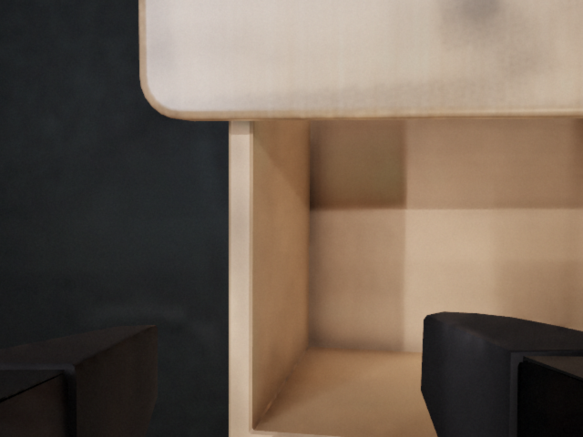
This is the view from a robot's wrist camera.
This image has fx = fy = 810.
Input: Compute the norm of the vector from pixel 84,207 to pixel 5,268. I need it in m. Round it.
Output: 0.04 m.
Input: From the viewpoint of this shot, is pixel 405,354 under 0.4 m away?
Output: Yep.
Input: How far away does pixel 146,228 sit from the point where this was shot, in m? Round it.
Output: 0.30 m.
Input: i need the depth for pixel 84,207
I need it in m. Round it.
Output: 0.30 m.
